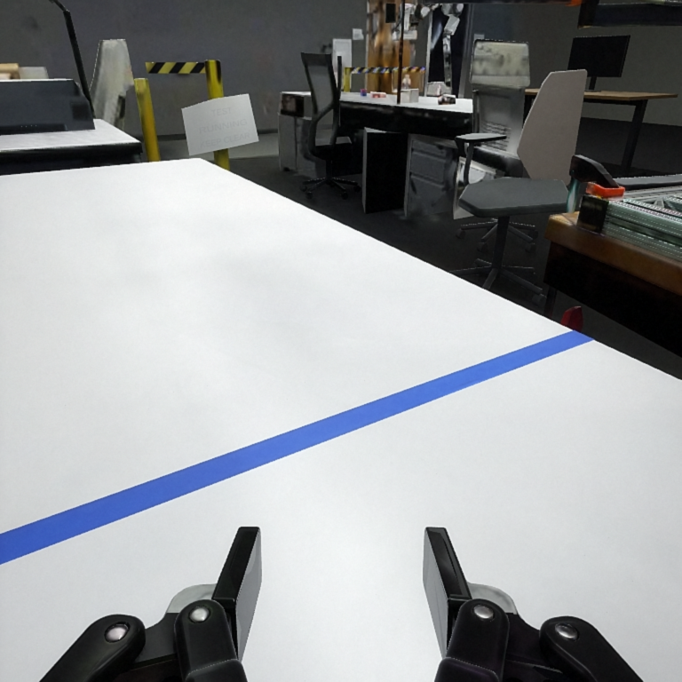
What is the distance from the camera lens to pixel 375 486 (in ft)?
1.064

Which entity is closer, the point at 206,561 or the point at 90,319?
the point at 206,561

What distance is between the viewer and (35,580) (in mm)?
266

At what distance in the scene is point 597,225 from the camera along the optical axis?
0.600m

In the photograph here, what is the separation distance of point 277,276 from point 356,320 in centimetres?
15.7

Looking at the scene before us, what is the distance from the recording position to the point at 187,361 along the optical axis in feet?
1.509

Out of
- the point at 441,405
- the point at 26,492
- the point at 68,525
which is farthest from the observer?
the point at 441,405

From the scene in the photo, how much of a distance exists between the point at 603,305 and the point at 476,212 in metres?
1.468

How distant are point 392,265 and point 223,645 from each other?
591mm

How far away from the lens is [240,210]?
92.8 cm

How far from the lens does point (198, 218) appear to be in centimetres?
88.2

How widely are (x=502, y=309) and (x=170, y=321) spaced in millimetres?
355

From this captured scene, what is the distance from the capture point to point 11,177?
3.978 ft

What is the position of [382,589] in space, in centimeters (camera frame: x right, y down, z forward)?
(2.1, 12.7, 26.1)

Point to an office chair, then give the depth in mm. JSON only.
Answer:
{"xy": [488, 211], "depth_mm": 1995}

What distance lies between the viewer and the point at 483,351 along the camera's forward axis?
1.558 feet

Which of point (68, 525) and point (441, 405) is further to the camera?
point (441, 405)

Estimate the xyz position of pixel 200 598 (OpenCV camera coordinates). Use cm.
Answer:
(-3.9, 7.1, 14.0)
